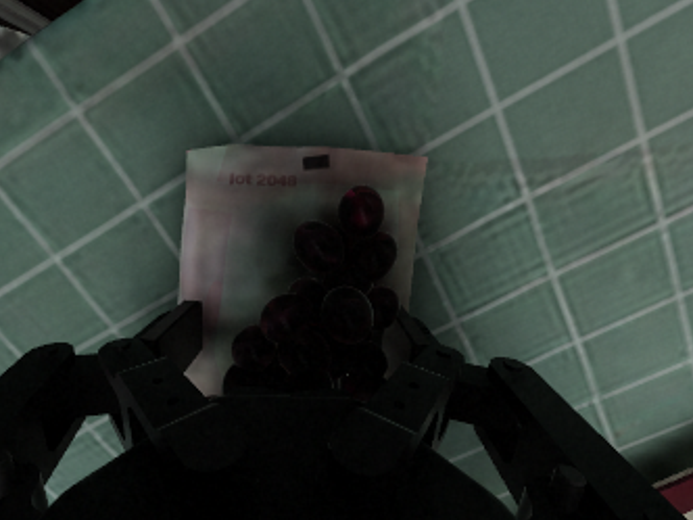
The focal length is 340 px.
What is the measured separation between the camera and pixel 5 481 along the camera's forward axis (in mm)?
53

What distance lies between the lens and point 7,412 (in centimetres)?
6.3

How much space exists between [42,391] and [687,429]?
0.961 ft

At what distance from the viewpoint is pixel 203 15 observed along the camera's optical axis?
12.4 centimetres

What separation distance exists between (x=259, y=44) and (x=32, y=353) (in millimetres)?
127

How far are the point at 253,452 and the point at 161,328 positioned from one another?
6.3 cm

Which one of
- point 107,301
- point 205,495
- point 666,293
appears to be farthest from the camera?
point 666,293

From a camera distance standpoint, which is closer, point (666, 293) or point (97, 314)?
point (97, 314)

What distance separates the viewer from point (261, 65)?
5.14 inches

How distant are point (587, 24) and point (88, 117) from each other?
19.0cm

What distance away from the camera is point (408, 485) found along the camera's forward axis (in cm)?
6.3

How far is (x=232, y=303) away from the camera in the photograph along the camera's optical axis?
0.135 meters

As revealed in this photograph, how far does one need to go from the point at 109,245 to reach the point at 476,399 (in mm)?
152

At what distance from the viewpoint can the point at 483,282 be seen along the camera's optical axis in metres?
0.166

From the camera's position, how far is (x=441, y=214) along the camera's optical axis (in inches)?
6.12

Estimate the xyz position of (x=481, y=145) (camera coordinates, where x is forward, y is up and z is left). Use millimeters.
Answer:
(151, 45, -51)

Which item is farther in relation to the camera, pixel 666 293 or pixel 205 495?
pixel 666 293

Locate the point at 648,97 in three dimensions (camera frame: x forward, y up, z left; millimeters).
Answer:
(156, 61, -113)

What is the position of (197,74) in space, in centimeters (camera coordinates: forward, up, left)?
(12.8, 6.9, 5.8)

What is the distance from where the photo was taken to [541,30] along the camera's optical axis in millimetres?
144

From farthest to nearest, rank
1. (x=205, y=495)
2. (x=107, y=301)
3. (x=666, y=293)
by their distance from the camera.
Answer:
(x=666, y=293), (x=107, y=301), (x=205, y=495)

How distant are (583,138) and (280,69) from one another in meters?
0.123
